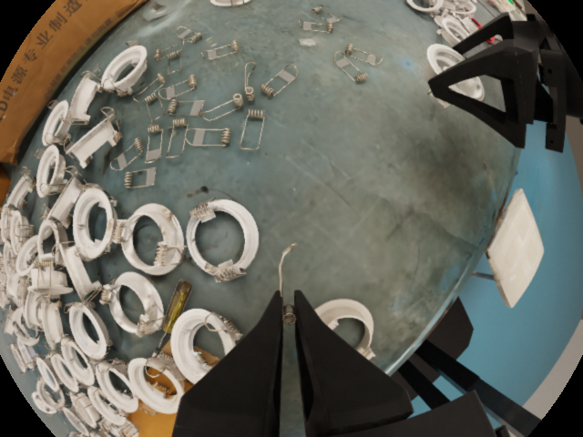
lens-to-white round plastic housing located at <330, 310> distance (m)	0.16
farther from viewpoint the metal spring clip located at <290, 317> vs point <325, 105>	point <325, 105>
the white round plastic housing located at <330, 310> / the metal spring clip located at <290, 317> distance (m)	0.07
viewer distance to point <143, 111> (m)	0.17
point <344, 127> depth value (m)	0.18
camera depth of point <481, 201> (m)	0.18
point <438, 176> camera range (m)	0.18
